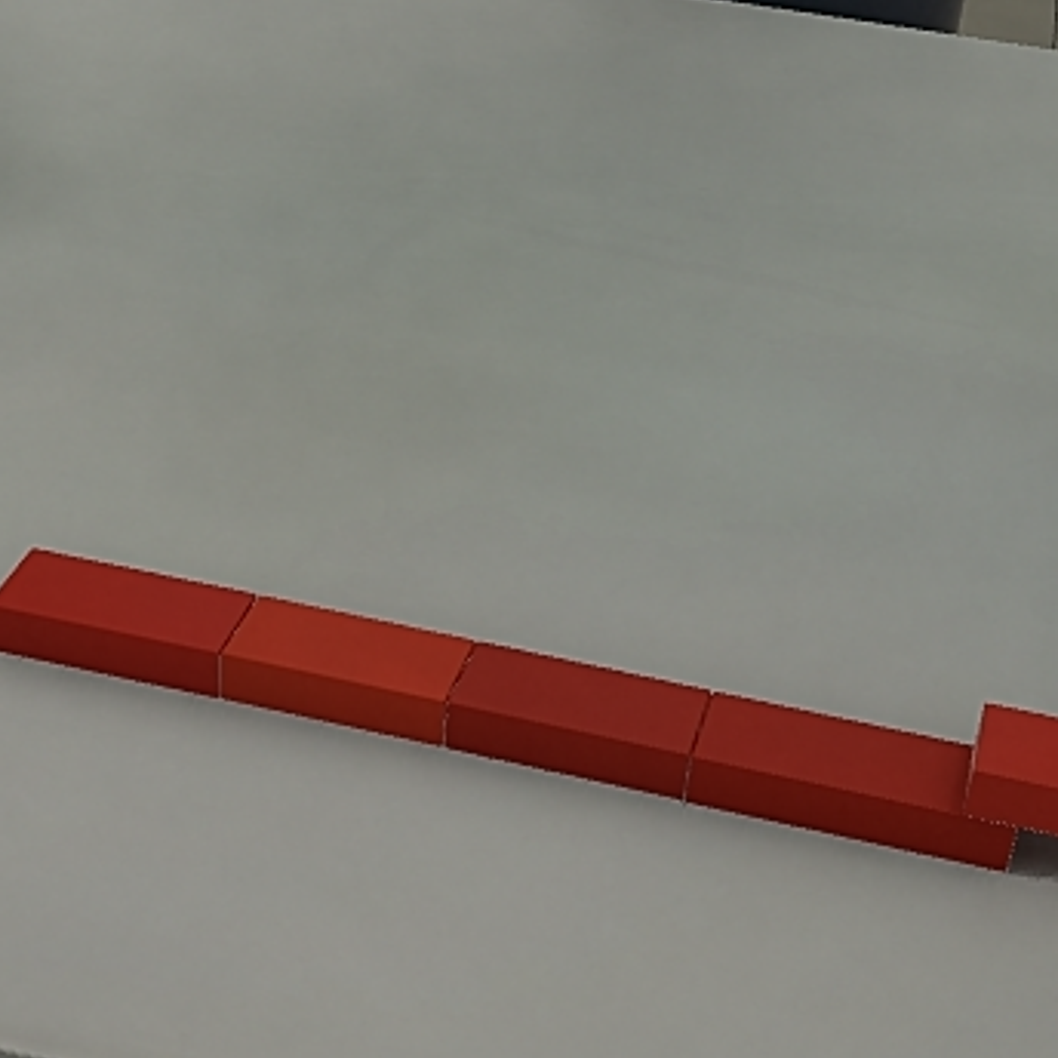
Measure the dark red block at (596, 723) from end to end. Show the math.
Real size ≈ 5.7 cm
Endpoints: (452, 691), (694, 745)
Apparent size = √((694 − 452)² + (745 − 691)²) = 248 px
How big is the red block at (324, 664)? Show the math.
Real size ≈ 5.4 cm
Endpoints: (228, 644), (451, 692)
Apparent size = √((451 − 228)² + (692 − 644)²) = 228 px
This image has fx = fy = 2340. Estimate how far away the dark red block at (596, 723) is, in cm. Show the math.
Depth = focal length × real size ÷ apparent size = 2340 × 5.7 ÷ 248 = 53.8 cm
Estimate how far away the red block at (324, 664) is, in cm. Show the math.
Depth = focal length × real size ÷ apparent size = 2340 × 5.4 ÷ 228 = 55.4 cm
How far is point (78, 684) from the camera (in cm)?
55.5
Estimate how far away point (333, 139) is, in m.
0.831
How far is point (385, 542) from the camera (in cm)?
61.7
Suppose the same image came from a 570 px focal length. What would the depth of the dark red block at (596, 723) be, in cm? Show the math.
Depth = focal length × real size ÷ apparent size = 570 × 5.7 ÷ 248 = 13.1 cm
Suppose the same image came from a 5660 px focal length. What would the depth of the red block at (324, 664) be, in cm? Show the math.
Depth = focal length × real size ÷ apparent size = 5660 × 5.4 ÷ 228 = 134.1 cm
